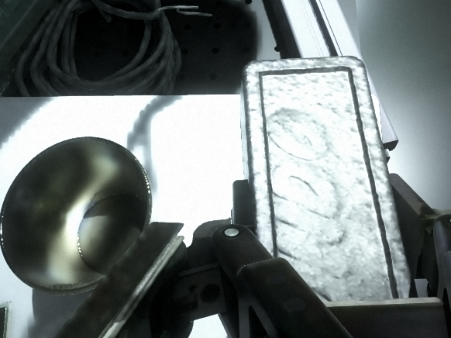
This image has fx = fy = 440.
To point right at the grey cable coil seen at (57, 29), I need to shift 17.4cm left and 4.9cm up.
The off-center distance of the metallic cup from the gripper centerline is 11.5cm left.
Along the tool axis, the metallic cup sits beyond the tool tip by 7.6cm.
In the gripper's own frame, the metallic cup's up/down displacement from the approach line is 4.5cm down.
